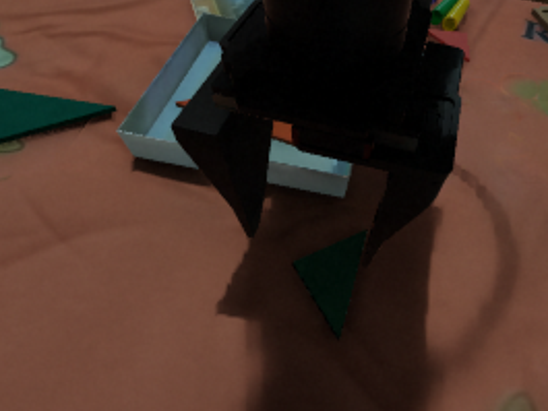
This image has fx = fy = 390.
Let me know the depth of the bedspread at 27,15.
=> 0.45 m
Could you estimate how far point 354,236 is from the camera?
=> 0.26 m
Depth estimate for the green triangle tile at 336,267, please.
=> 0.24 m
Find the depth of point 327,106.
=> 0.14 m
